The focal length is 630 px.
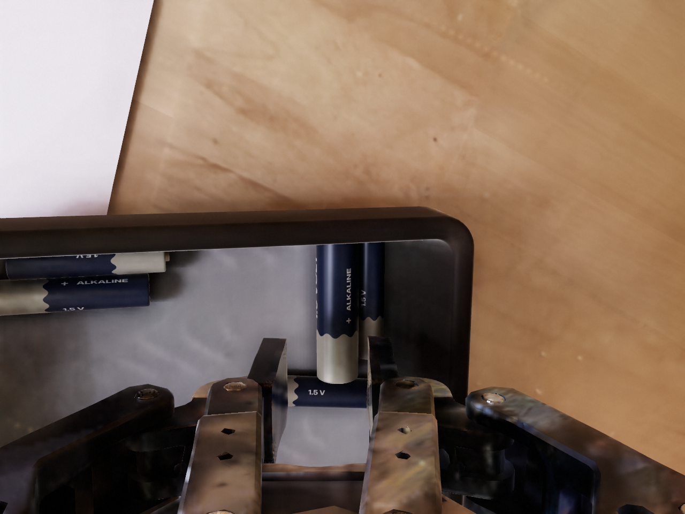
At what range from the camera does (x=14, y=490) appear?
3.95 inches

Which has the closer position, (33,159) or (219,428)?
(219,428)

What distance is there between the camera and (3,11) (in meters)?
0.174

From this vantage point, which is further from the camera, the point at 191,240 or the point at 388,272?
the point at 388,272

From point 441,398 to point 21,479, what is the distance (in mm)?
89

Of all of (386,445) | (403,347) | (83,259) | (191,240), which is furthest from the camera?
(403,347)

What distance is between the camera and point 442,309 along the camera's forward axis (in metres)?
0.181

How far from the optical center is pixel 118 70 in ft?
0.608

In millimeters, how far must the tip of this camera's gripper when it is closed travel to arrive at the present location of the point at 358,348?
30

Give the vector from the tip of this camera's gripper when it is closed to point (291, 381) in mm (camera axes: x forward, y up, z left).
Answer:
(22, -8, 12)

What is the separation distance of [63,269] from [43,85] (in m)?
0.053

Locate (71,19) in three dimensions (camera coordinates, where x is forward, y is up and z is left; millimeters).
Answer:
(179, 67, 77)

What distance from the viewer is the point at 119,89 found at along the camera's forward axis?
0.186 meters

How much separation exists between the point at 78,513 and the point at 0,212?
0.104m

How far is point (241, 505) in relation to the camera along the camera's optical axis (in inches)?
3.54

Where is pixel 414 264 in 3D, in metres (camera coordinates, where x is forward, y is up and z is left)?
(0.193, -0.002, -0.022)

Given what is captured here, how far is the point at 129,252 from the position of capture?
0.148 m

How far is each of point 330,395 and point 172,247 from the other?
88 millimetres

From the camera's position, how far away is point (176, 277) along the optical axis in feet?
0.658

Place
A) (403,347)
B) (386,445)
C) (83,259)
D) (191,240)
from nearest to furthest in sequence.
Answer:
(386,445), (191,240), (83,259), (403,347)

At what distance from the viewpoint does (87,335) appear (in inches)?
7.74

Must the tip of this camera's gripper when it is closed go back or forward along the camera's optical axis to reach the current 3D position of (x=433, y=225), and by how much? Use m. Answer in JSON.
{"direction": "back", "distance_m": 0.021}

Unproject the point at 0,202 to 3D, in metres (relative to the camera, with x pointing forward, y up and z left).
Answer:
(0.184, 0.016, 0.100)

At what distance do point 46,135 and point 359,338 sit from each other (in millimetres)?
116

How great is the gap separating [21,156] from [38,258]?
3.1 centimetres

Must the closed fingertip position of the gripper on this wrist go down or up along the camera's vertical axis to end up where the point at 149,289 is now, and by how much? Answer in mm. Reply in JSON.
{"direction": "up", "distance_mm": 23}

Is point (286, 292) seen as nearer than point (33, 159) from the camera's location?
No
